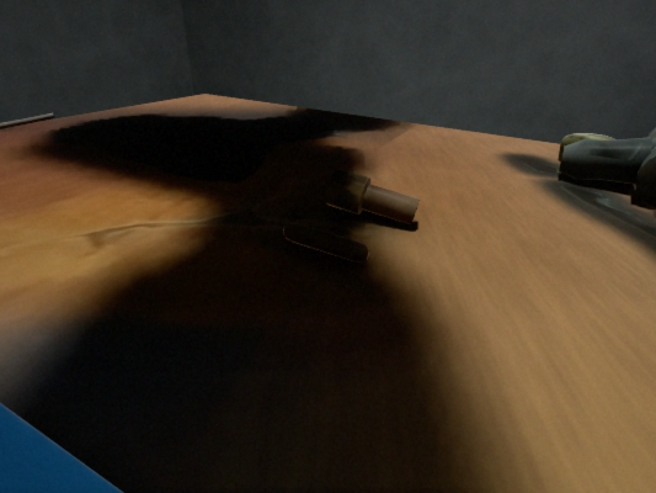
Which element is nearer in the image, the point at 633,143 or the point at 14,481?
the point at 14,481

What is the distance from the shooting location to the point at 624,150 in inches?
6.27

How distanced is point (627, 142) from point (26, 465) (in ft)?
0.72

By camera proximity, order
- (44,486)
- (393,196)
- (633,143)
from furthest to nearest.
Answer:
(633,143) > (393,196) > (44,486)

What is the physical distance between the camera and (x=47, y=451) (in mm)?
38

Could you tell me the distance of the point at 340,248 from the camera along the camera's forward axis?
0.10 metres

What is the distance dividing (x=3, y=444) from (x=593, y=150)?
21.3cm

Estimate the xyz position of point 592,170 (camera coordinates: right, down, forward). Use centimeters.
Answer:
(12.2, -3.5, 16.7)

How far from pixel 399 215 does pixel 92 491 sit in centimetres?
10.6

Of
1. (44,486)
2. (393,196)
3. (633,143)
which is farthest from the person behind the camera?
(633,143)

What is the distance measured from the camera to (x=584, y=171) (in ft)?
0.55

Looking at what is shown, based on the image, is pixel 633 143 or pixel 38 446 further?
pixel 633 143

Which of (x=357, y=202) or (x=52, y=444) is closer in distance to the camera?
(x=52, y=444)

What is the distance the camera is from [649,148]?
0.508 feet

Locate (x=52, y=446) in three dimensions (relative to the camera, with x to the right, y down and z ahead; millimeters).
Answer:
(-32, 23, 39)

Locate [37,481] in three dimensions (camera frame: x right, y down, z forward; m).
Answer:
(-0.030, 0.025, 0.035)

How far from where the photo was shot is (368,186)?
0.411 ft

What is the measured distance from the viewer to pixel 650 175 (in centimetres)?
14.6

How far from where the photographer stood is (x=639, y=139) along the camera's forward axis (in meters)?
0.16

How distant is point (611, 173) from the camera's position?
0.538 ft
